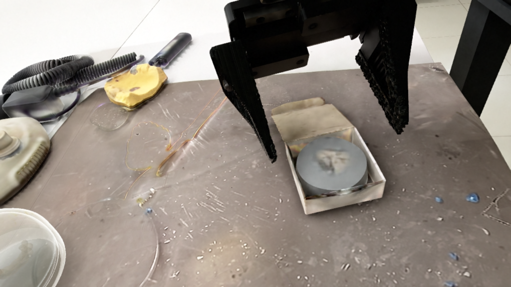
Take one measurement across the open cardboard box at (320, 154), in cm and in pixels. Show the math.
Actual span ≈ 5.5 cm
Opposite edges: (289, 165), (363, 140)
Apparent span = √((363 - 289)² + (165 - 140)²) = 78 px
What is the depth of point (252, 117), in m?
0.205
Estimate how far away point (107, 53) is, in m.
0.437
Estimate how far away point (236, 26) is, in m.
0.210
